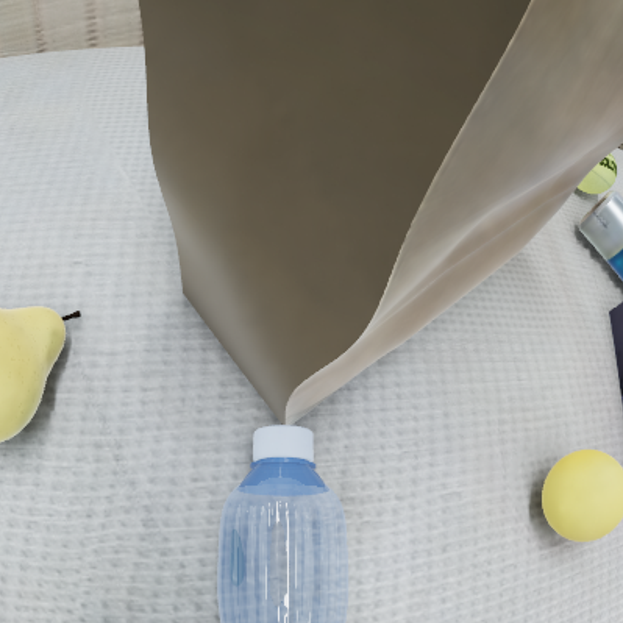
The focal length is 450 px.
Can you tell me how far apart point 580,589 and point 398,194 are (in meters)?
0.31

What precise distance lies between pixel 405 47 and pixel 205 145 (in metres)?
0.09

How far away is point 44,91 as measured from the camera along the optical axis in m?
0.35

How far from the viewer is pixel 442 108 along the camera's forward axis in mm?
85

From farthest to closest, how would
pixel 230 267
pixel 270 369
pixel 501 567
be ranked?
1. pixel 501 567
2. pixel 270 369
3. pixel 230 267

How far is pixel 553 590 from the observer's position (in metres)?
0.24

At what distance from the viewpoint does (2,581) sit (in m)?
0.17

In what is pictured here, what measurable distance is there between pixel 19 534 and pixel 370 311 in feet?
0.71

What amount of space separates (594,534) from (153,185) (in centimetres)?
39.1

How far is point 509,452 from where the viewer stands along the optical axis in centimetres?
28.0

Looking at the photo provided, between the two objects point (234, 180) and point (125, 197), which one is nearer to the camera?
point (234, 180)

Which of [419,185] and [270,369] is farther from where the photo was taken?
[270,369]

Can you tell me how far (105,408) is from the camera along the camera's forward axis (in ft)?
0.76

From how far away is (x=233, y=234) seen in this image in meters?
0.17

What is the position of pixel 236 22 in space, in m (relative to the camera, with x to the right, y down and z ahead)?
(-0.020, -0.082, 0.107)

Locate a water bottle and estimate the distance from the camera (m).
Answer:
[284, 605], 0.153 m

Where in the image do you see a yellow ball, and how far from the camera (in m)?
[590, 492], 0.219 m

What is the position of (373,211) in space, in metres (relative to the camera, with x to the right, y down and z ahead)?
(0.017, -0.027, 0.119)

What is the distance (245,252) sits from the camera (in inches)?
6.85
